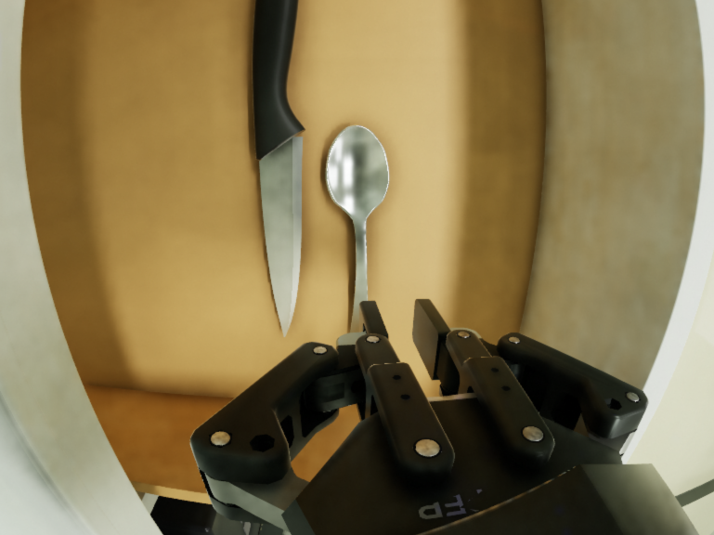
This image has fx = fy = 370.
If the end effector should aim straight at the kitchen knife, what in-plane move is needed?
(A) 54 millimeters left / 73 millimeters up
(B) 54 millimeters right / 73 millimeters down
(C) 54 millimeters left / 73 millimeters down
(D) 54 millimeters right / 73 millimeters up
A

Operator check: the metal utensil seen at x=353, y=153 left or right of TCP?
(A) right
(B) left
B

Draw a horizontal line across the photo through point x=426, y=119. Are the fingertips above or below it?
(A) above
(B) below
B

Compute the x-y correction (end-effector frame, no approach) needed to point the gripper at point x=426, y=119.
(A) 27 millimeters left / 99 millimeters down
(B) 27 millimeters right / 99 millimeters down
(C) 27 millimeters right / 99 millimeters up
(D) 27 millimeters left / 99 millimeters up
C

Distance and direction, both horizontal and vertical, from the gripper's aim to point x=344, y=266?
19 millimeters left / 7 millimeters up

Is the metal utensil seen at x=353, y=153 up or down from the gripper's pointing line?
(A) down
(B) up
B

